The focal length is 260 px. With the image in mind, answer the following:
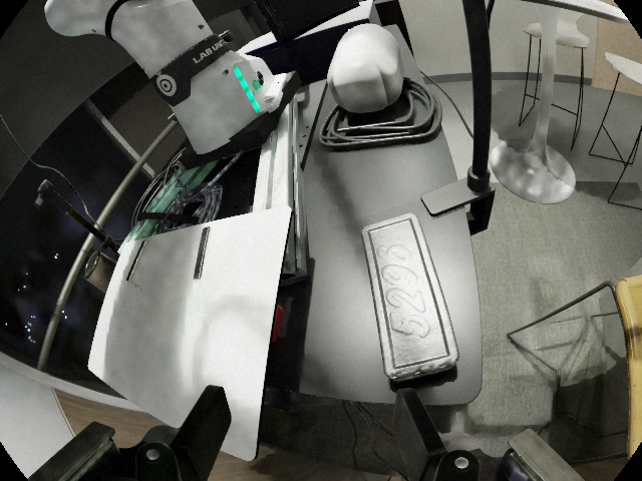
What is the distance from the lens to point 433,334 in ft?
0.50

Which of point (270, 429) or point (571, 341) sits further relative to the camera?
point (270, 429)

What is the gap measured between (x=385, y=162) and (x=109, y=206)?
1.12 m

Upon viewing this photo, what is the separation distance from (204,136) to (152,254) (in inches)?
6.83

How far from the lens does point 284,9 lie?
369 millimetres

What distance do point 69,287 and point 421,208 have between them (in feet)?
3.83

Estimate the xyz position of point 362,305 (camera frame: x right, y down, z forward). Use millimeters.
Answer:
(34, 54, 210)

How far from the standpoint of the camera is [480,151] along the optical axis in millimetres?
182

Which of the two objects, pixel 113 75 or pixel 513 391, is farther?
pixel 113 75

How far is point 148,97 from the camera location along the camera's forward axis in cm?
108.8

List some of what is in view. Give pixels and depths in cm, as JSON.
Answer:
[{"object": "grey rectangular block", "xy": [418, 338], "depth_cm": 15.4}, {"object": "grey cable coil", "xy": [212, 189], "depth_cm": 32.9}, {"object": "thin rectangular panel", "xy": [202, 320], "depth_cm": 19.2}, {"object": "yellow chair", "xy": [560, 405], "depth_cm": 57.0}, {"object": "white rounded container", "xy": [367, 88], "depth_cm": 30.1}]

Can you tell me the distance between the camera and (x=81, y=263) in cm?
72.3

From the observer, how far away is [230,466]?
1.879 feet

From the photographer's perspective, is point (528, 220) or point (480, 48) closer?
point (480, 48)

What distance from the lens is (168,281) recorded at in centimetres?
23.4

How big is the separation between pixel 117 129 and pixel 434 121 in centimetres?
139.8

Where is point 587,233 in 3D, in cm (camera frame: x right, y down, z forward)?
(140.3, -3.4, 86.1)

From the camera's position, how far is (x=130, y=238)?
0.36 m
